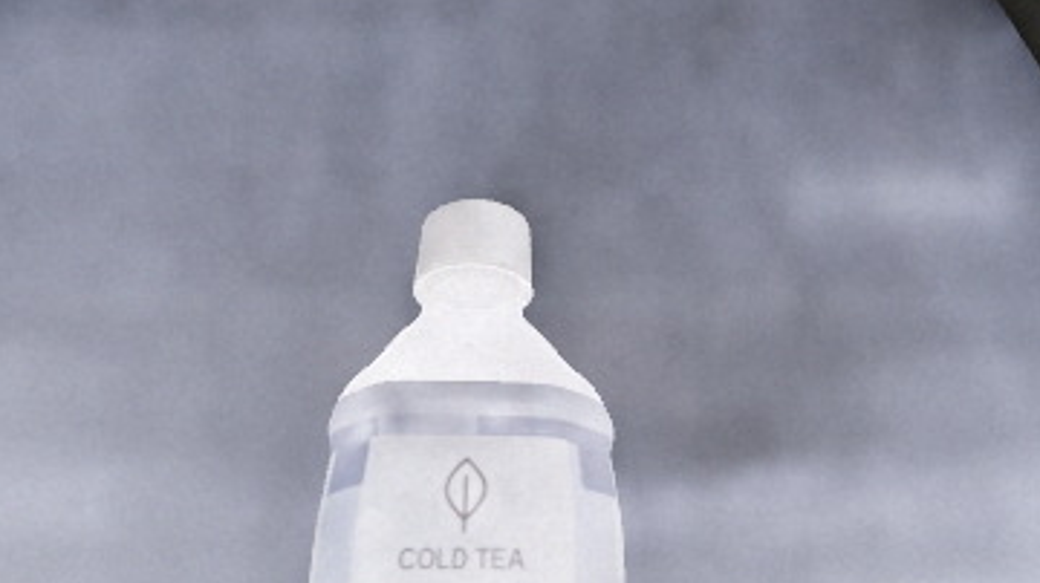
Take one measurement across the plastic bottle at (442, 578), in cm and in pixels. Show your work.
Real span ~ 5.9 cm
Endpoints: (309, 578), (623, 578)
Span in the image = 623 - 309 = 314 px
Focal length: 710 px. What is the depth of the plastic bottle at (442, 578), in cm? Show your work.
Distance from the camera = focal length * real span / span in the image = 710 * 5.9 / 314 = 13.3 cm
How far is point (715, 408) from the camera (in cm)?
22.6
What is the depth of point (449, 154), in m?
0.286
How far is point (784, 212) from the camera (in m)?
0.270
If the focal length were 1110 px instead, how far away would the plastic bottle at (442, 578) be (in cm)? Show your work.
Distance from the camera = focal length * real span / span in the image = 1110 * 5.9 / 314 = 20.9 cm
